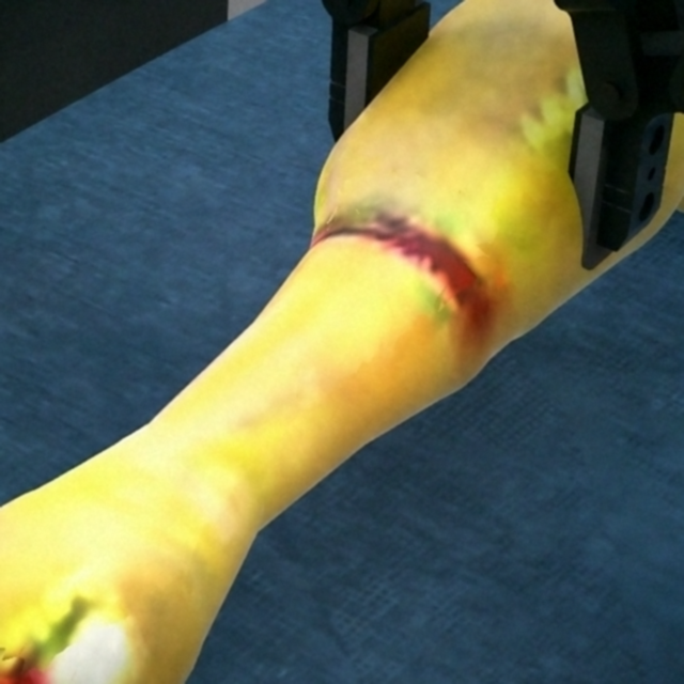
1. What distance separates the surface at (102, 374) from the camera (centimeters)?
53.0 cm.
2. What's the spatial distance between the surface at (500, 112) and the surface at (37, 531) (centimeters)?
14.3 cm.
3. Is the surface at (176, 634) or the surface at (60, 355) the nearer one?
The surface at (176, 634).
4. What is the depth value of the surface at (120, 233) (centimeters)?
58.2 cm.
